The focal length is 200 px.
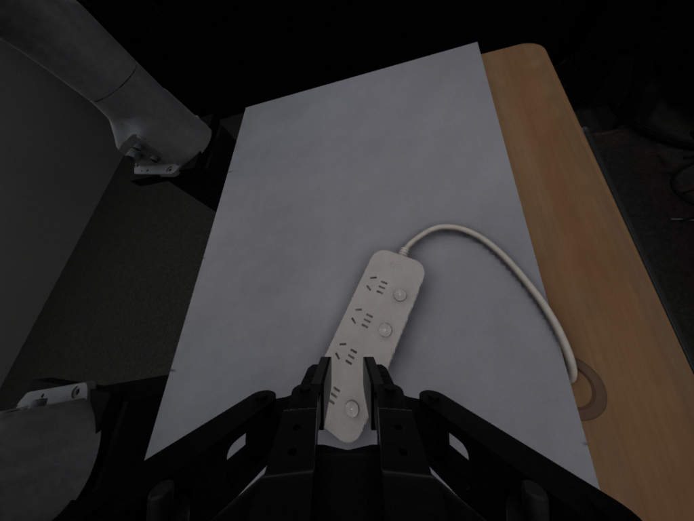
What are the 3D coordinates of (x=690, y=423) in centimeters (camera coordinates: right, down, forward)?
(30.6, 14.5, 17.9)

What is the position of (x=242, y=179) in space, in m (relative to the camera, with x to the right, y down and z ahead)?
(-0.216, -0.168, 0.417)

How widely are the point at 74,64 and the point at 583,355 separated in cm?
77.8

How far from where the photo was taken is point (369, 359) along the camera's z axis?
0.429 ft

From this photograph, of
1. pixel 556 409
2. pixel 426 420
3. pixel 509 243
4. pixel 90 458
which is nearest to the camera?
pixel 426 420

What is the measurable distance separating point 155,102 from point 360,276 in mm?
514

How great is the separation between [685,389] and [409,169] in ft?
1.204

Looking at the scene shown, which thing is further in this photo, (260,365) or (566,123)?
(566,123)

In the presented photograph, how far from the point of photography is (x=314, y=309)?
0.284m

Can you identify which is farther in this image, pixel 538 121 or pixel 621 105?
pixel 621 105

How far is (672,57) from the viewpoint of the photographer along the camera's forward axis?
2.922 feet

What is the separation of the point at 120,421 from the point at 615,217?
0.736 metres

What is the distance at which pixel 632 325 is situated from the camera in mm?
209

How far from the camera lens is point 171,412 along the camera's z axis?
28.7 centimetres

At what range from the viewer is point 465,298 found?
9.51 inches

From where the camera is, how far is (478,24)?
3.449 ft

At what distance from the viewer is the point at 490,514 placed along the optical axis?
2.42 inches
